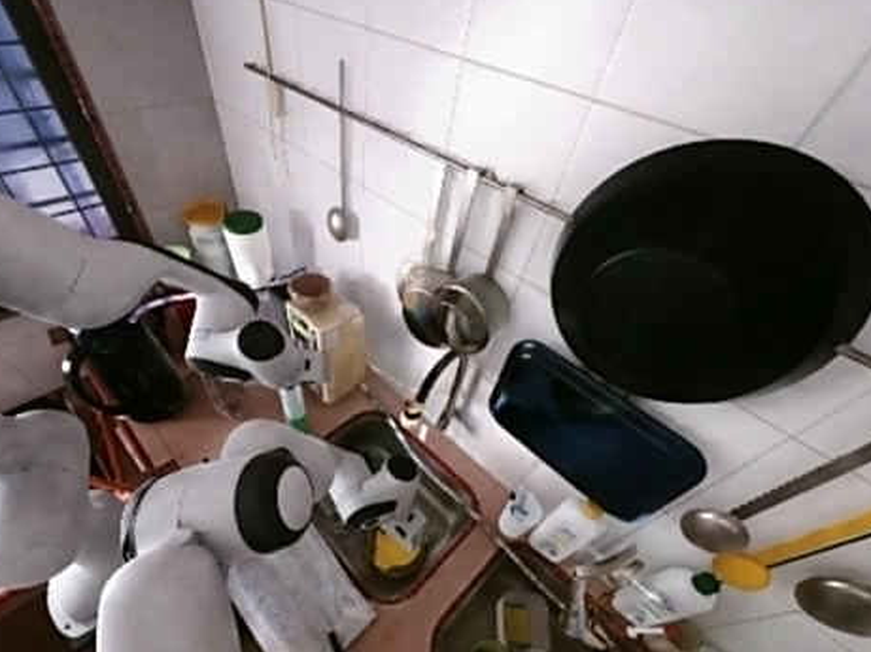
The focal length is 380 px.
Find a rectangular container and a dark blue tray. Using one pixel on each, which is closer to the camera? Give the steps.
Rectangular container: at (535, 600), depth ≈ 89.9 cm
Dark blue tray: at (592, 456), depth ≈ 65.7 cm
Depths: 65.7 < 89.9
Closer: dark blue tray
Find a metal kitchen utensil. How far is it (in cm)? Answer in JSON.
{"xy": [465, 299], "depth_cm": 64.5}
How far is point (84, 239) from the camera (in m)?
0.429
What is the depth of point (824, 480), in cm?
45.7
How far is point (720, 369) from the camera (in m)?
0.421
